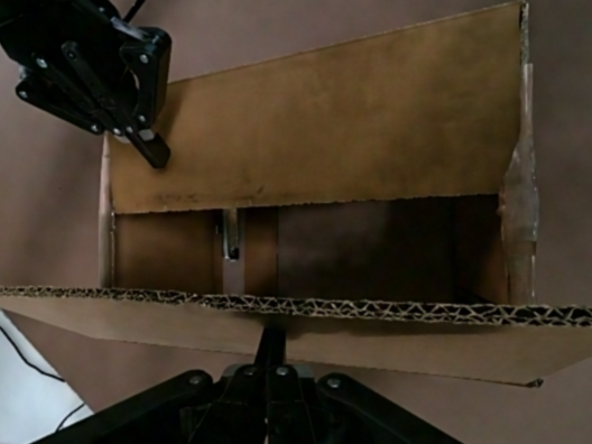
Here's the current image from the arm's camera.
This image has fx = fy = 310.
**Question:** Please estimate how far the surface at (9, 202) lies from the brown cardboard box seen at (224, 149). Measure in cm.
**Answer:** approx. 68.2 centimetres

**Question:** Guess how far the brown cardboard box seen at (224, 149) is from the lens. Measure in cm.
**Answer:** approx. 26.0 centimetres

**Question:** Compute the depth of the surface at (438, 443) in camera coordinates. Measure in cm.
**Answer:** approx. 7.8 centimetres

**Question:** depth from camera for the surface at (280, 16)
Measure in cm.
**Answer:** approx. 47.7 centimetres

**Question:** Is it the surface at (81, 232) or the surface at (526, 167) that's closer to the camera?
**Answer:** the surface at (526, 167)

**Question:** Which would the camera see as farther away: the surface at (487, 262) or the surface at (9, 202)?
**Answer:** the surface at (9, 202)

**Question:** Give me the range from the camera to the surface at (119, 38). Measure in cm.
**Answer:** approx. 18.4 centimetres

